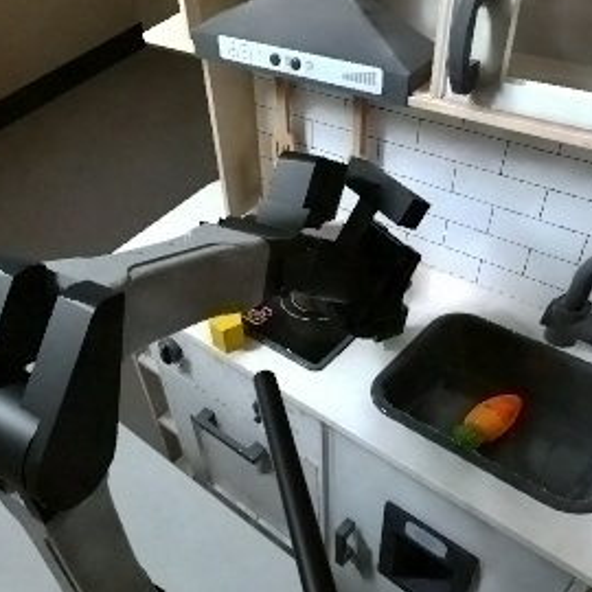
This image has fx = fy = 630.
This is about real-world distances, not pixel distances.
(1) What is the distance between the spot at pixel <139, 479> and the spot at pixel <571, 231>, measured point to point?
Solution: 55.1 cm
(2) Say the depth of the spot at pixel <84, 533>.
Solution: 38.0 cm
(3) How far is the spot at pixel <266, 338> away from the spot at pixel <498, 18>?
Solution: 38.5 cm
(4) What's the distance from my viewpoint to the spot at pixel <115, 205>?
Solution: 203.6 cm
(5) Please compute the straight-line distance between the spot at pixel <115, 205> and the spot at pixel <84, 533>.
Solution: 177.6 cm
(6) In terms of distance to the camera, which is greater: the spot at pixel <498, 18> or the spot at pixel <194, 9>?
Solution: the spot at pixel <194, 9>
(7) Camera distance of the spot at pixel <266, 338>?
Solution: 76.4 cm
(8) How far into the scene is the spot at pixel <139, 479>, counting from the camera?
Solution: 75.3 cm
